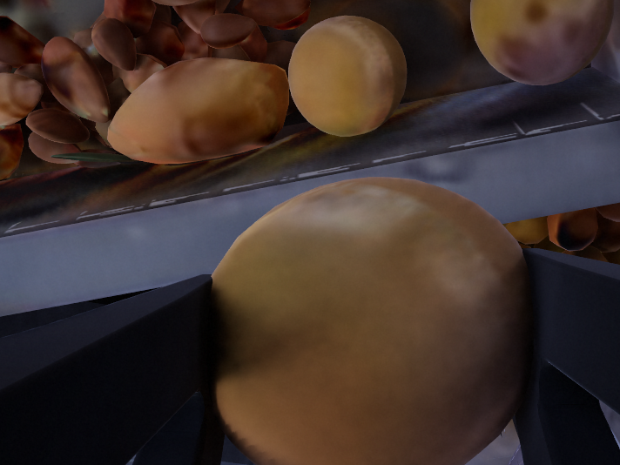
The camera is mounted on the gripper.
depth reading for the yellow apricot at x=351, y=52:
189 mm
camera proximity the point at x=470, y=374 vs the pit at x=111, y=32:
the point at x=470, y=374
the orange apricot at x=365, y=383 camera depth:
60 mm
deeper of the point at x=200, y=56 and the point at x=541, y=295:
the point at x=200, y=56
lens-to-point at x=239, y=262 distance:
68 mm
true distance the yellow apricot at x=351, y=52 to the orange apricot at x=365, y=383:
145 mm
